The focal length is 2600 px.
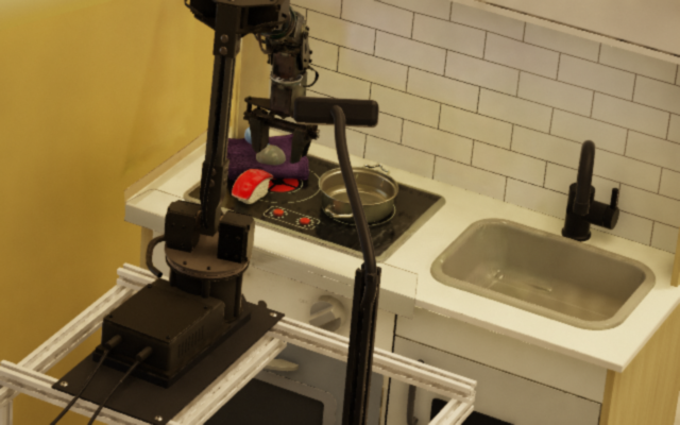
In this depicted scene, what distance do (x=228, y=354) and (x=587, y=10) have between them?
580mm

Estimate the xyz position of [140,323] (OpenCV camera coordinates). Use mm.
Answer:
(-219, 122, 2860)

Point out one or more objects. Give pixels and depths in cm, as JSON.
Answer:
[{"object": "oven knob", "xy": [323, 317], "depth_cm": 311.0}, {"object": "tap lever", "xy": [608, 219], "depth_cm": 316.6}, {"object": "spoon", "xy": [270, 155], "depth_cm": 327.4}, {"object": "toy food", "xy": [258, 184], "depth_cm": 320.2}]

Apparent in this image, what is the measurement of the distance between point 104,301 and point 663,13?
0.730 metres

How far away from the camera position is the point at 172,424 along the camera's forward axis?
110.02 inches

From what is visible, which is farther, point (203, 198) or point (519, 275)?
point (519, 275)

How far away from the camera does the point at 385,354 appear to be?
2.952 meters

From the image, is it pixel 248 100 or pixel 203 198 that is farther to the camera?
pixel 248 100

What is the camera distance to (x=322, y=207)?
321.7 centimetres

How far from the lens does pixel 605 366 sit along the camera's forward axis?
2965 millimetres

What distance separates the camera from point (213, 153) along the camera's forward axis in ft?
9.447

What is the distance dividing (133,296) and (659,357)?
660mm

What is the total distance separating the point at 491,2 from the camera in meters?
3.084

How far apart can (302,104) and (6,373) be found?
17.70 inches

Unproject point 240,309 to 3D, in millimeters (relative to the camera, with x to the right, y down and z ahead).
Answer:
(-114, 111, 2977)

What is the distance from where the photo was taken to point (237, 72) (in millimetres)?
3299

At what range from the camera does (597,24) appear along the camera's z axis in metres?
3.029
